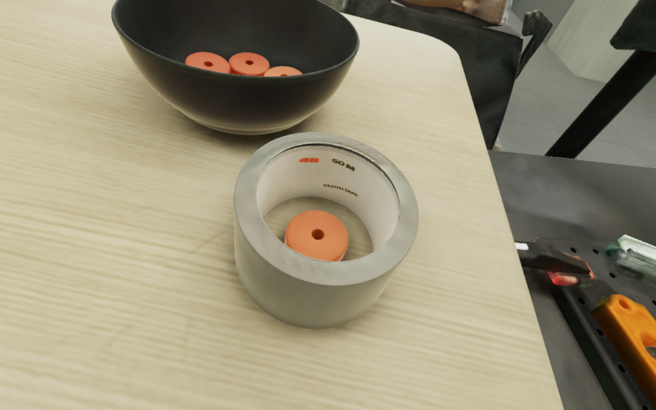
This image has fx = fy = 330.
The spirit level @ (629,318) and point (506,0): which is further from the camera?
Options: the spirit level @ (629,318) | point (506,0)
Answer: point (506,0)
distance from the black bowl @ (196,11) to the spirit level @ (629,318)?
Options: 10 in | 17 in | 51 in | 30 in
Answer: 17 in
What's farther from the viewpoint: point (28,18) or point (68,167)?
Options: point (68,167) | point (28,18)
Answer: point (28,18)
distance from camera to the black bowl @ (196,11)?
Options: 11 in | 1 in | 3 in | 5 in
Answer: 11 in
